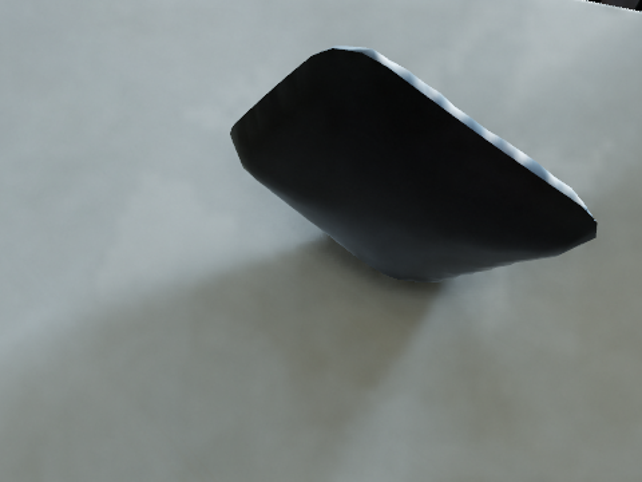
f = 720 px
**What distance is the black pouch @ (459, 188) from the camera at?
[1] 20.5 cm
[2] 9.6 cm**
[1] 20.5 cm

**Taking depth into account, what's the distance between the black pouch @ (459, 188) and the spot at (186, 471)?
[1] 69.3 cm
[2] 31.6 cm
[3] 14.4 cm
[4] 152.0 cm**
[3] 14.4 cm

**what is distance of the spot at (425, 403) to the camera
[1] 27.1 cm
[2] 40.3 cm**
[1] 27.1 cm

**the spot at (602, 31) further from lens than the spot at (417, 443)
[1] No
[2] Yes**
[2] Yes

**Estimate the distance between the camera and the spot at (487, 336).
[1] 83.8 cm
[2] 16.2 cm
[3] 48.5 cm
[4] 28.1 cm**
[4] 28.1 cm

